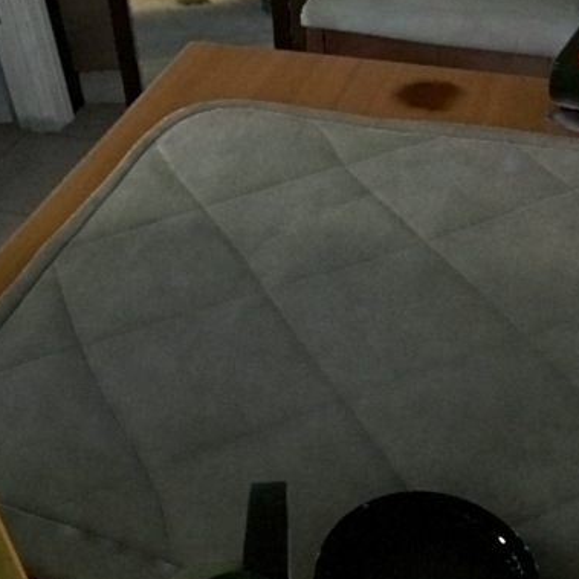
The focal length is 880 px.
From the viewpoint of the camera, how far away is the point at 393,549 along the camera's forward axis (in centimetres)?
18.6

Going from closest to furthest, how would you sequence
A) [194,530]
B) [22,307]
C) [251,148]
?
[194,530] < [22,307] < [251,148]

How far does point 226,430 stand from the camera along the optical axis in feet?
0.712

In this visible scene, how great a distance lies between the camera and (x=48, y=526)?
0.195 m

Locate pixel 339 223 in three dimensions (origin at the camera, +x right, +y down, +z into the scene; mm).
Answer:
(16, -21, 282)

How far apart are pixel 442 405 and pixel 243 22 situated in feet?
6.019

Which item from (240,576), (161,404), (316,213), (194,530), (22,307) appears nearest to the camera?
(240,576)

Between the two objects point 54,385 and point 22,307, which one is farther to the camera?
point 22,307

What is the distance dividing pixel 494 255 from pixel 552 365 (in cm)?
4.7

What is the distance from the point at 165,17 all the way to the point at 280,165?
1743mm

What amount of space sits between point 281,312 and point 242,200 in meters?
0.058

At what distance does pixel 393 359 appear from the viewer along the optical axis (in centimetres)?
23.4

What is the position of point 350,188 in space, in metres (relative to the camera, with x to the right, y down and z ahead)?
(0.020, -0.034, 0.298)

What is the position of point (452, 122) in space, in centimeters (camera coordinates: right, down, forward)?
(6.3, -6.4, 34.4)

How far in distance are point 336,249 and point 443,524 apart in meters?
0.107

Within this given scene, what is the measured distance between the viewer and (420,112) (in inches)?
13.81

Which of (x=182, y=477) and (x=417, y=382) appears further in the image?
(x=417, y=382)

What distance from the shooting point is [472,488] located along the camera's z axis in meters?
0.200

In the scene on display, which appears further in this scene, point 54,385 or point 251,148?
point 251,148

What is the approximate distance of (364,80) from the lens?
0.373m

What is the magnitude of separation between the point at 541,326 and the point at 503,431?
0.042 metres

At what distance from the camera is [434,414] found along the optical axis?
0.714ft

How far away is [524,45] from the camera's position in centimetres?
136.5
